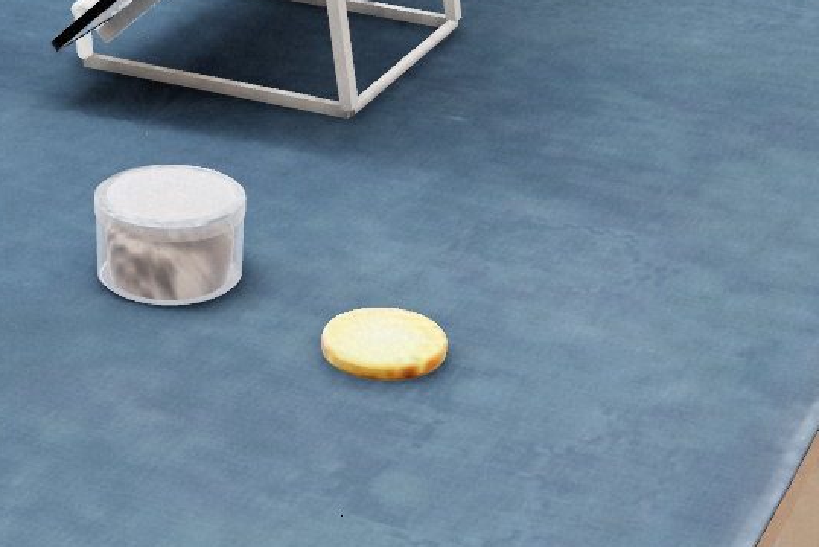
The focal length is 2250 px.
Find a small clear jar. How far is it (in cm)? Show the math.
Position in the image: (159, 271)
Endpoints: (97, 261), (241, 262)
Apparent size = sqrt((241 - 97)^2 + (262 - 261)^2) = 144 px
Physical size: about 5.9 cm
Distance from the camera = focal length * physical size / apparent size = 2250 * 5.9 / 144 = 92.2 cm
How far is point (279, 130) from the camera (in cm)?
107.7
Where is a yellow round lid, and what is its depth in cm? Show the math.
Position in the image: (369, 331)
Endpoints: (321, 344), (446, 344)
Apparent size = 446 - 321 = 125 px
Physical size: about 4.8 cm
Distance from the camera = focal length * physical size / apparent size = 2250 * 4.8 / 125 = 86.4 cm
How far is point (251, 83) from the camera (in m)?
1.133
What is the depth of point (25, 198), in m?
1.001
